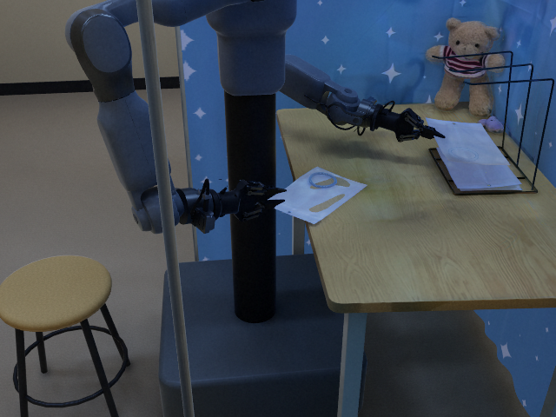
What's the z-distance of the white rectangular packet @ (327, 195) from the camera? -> ~1.58 metres
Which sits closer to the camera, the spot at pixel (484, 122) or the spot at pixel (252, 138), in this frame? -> the spot at pixel (252, 138)
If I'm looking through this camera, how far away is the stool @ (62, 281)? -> ~1.76 metres
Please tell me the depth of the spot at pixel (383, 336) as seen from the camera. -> ~2.22 metres
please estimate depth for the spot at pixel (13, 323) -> ~1.63 metres
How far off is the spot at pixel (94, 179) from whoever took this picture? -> ~3.20 metres
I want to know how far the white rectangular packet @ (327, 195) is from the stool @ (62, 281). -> ~0.78 metres
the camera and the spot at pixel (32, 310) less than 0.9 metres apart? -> no
